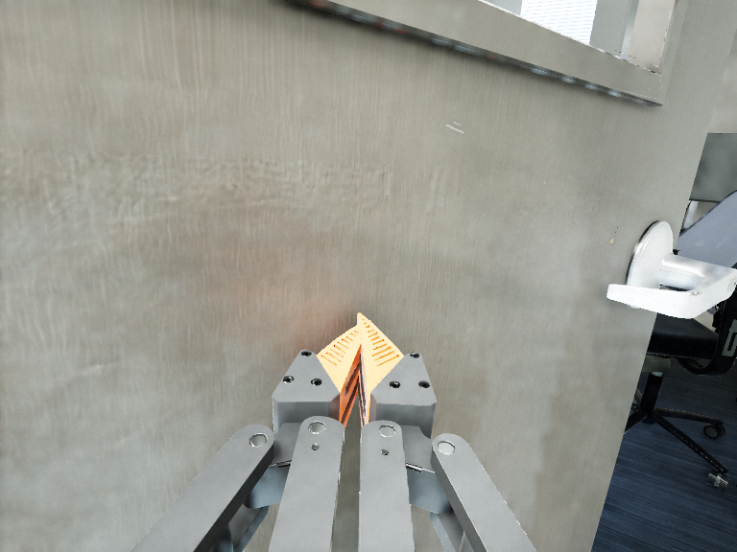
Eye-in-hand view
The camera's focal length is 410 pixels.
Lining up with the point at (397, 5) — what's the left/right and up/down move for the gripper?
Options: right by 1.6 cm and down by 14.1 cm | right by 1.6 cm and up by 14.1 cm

right by 1.6 cm and up by 14.1 cm

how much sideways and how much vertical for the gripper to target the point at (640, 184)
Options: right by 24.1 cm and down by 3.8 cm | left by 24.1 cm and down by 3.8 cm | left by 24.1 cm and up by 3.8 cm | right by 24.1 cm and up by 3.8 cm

right by 24.1 cm and up by 3.8 cm

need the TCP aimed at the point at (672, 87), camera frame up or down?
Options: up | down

up

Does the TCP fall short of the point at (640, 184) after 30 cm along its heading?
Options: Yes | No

No

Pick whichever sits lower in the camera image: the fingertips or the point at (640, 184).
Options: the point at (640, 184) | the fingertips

the fingertips

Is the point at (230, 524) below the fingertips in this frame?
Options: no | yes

yes

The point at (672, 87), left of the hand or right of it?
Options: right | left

right

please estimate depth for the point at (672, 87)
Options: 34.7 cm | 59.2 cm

34.7 cm

